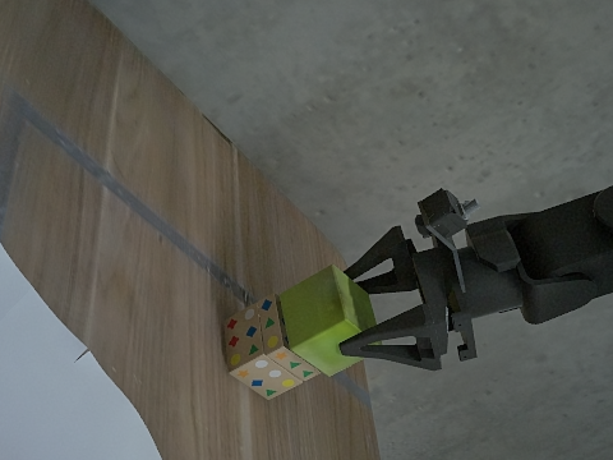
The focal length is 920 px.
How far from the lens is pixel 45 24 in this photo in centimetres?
77.2

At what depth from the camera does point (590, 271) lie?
70.9 centimetres

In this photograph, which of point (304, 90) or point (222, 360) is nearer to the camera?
point (222, 360)

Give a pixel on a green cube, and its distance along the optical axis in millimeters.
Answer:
[310,303], 731 millimeters

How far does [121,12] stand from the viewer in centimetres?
88.4

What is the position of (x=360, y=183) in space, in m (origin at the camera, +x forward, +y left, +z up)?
(1.057, -0.062, 0.053)

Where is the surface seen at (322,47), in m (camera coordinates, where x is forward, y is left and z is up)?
(0.935, -0.016, 0.184)

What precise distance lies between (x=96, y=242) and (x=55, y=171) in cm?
6.0

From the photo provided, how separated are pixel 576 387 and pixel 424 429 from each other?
0.747ft

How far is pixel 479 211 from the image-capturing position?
1.105 m

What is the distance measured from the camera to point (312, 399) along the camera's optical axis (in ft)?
2.787

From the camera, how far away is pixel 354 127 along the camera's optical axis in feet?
3.294

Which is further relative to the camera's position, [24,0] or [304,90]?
[304,90]

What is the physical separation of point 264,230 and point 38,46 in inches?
12.23

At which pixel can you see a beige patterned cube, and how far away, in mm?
(261,330), 746 mm

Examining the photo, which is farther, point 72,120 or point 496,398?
point 496,398

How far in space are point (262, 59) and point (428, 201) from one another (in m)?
0.332

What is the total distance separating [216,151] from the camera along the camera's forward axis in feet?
3.113

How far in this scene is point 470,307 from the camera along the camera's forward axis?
2.358 feet
